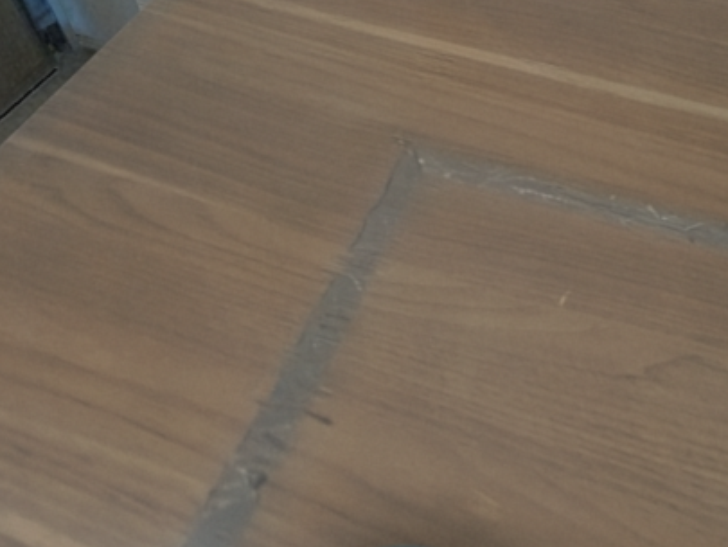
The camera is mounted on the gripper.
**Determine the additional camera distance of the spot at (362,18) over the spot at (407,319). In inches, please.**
6 in

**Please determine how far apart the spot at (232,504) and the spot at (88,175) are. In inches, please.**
8 in

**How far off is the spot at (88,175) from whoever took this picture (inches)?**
14 in

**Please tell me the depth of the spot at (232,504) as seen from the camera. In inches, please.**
9 in

